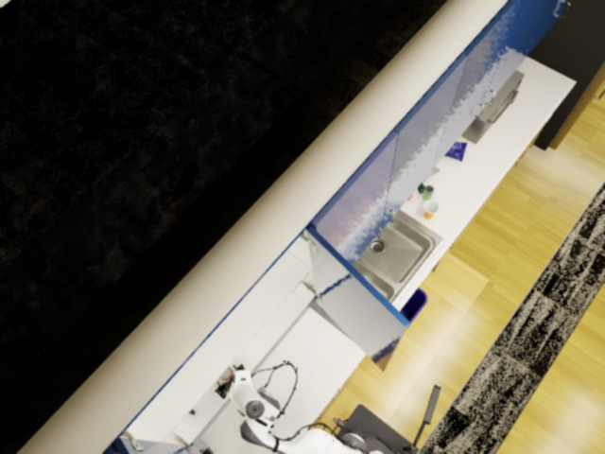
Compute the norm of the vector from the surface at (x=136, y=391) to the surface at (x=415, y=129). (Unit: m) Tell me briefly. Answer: 1.31 m or so.
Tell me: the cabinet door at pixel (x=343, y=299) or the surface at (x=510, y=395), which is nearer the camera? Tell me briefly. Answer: I'd say the surface at (x=510, y=395).
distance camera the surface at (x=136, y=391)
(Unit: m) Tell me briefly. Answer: 1.34 m or so.
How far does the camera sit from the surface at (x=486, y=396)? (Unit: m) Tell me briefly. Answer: Estimated at 1.02 m.
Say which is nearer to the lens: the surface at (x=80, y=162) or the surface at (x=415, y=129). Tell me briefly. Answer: I'd say the surface at (x=80, y=162).
